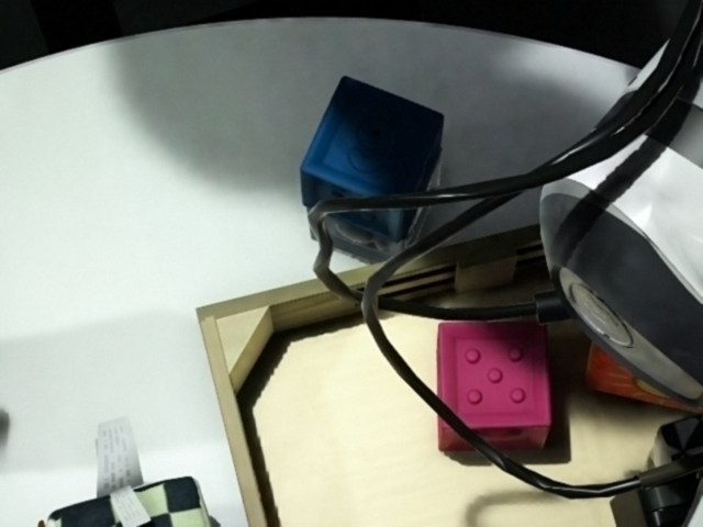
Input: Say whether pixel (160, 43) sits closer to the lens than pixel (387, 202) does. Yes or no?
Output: no
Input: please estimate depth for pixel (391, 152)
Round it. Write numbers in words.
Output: one hundred four centimetres
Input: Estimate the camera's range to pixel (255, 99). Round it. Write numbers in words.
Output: one hundred sixteen centimetres
